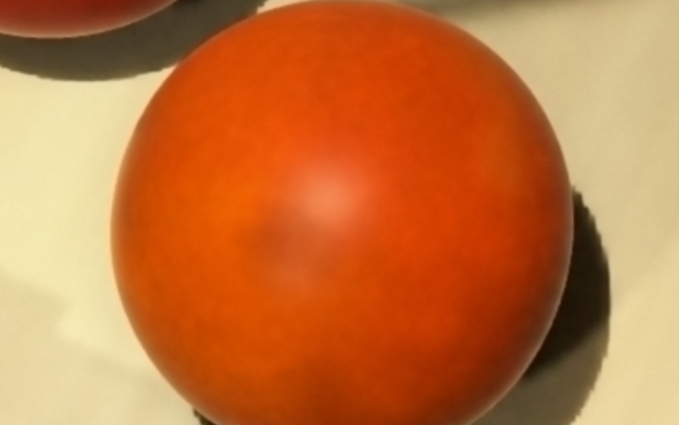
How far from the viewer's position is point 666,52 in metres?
0.52

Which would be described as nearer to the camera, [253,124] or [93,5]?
[253,124]

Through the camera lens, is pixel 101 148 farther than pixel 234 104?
Yes

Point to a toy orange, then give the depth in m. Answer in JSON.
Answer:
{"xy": [394, 307], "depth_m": 0.436}

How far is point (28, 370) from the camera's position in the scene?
1.637 feet

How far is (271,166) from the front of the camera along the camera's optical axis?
0.44 metres

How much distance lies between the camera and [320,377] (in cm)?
44.0

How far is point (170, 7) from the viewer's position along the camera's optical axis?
52.3 centimetres

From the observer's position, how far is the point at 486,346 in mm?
445

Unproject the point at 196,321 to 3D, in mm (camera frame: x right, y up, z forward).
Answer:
(-21, -16, 444)

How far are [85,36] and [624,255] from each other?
101 mm

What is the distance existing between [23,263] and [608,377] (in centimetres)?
10.0

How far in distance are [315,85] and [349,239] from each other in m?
0.03

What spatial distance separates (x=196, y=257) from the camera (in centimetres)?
44.1

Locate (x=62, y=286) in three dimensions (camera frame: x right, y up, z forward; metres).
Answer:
(-0.047, -0.012, 0.504)

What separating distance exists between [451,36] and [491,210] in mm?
32

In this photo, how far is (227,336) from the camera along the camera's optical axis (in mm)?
442
